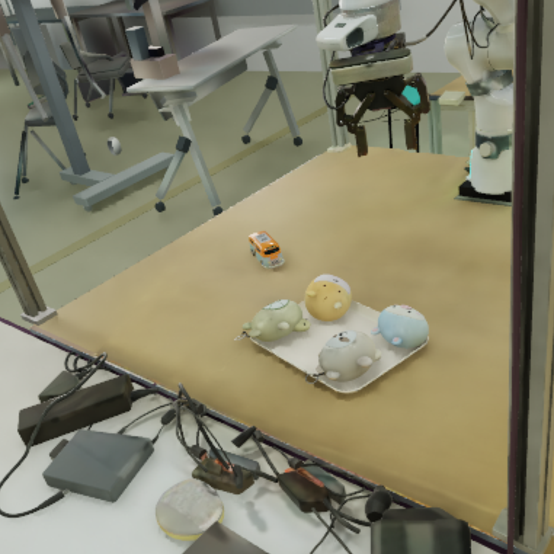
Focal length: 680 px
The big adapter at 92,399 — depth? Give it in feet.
4.0 ft
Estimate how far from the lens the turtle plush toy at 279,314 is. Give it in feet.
4.2 ft
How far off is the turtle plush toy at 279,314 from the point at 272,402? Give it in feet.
0.6 ft
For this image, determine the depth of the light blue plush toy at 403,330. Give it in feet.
3.9 ft
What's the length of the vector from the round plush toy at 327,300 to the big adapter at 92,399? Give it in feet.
1.6 ft
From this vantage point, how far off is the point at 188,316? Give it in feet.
4.9 ft
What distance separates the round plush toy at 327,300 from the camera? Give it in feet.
4.3 ft
